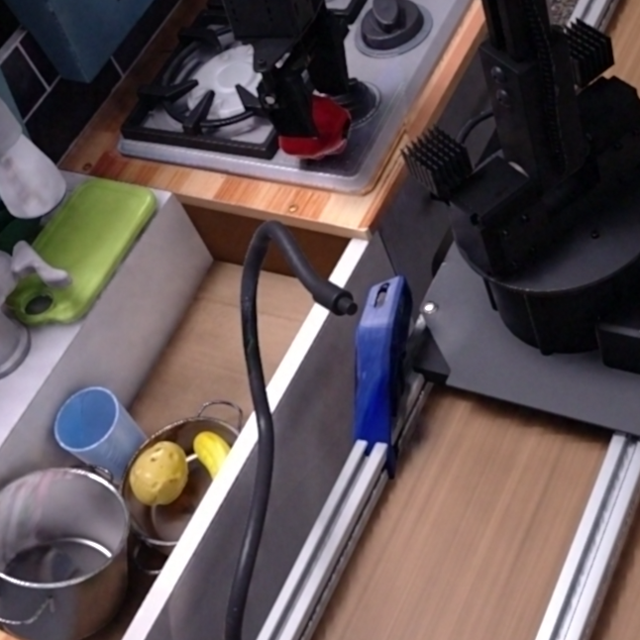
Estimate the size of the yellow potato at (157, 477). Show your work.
True size ≈ 4.1 cm
Edges: (137, 497), (183, 452)
Apparent size = √((183 - 137)² + (497 - 452)²) = 64 px
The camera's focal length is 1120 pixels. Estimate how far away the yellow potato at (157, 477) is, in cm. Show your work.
Depth = focal length · true size / apparent size = 1120 · 4.1 / 64 = 71.8 cm
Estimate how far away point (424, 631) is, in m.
0.565
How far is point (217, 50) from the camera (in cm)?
84.3
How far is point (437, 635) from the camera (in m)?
0.562
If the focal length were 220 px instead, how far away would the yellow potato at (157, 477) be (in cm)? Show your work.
Depth = focal length · true size / apparent size = 220 · 4.1 / 64 = 14.1 cm
